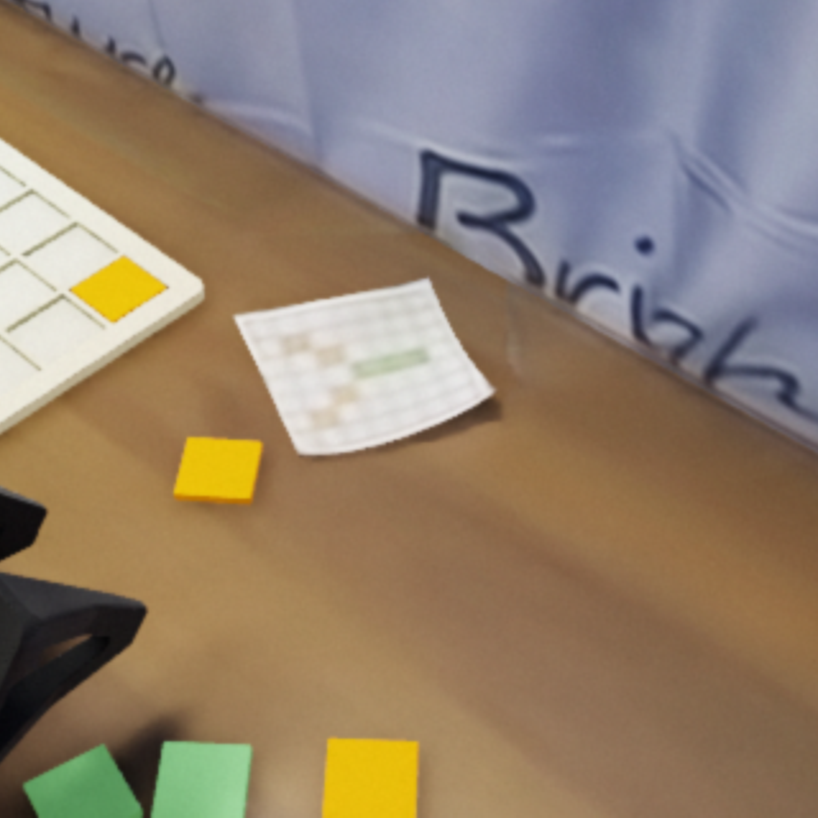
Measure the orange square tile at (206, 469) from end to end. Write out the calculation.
Real size ≈ 2.7 cm
Opposite edges: (179, 467), (258, 473)
Size in pixels = √((258 − 179)² + (473 − 467)²) = 79 px
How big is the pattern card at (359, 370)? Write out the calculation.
Real size ≈ 7.0 cm
Opposite edges: (268, 387), (464, 351)
Size in pixels = √((464 − 268)² + (387 − 351)²) = 199 px
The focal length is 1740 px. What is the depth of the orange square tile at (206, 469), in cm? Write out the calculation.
Distance = focal length × real size ÷ size in pixels = 1740 × 2.7 ÷ 79 = 59.5 cm
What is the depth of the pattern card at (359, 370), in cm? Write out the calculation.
Distance = focal length × real size ÷ size in pixels = 1740 × 7.0 ÷ 199 = 61.2 cm
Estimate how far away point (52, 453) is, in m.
0.60
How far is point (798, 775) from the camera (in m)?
0.48
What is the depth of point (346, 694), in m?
0.52
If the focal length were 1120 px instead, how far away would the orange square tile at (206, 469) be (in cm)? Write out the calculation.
Distance = focal length × real size ÷ size in pixels = 1120 × 2.7 ÷ 79 = 38.3 cm
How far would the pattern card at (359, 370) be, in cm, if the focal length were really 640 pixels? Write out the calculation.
Distance = focal length × real size ÷ size in pixels = 640 × 7.0 ÷ 199 = 22.5 cm
